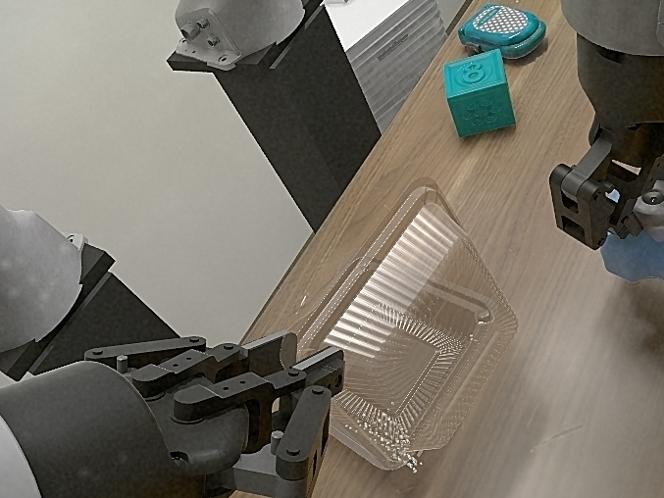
Between the spot at pixel (654, 422) and the teal block seen at (480, 80), which is further from where the shot was taken?
The teal block seen at (480, 80).
Between the clear plastic container seen at (425, 290) and the spot at pixel (325, 51), which is further from where the shot was taken?
The spot at pixel (325, 51).
Between the spot at pixel (308, 186) and the spot at pixel (287, 479), which is further from where the shot was taken?
The spot at pixel (308, 186).
Between the spot at pixel (522, 53) and the spot at pixel (345, 33), which is further from where the shot was taken?
The spot at pixel (345, 33).
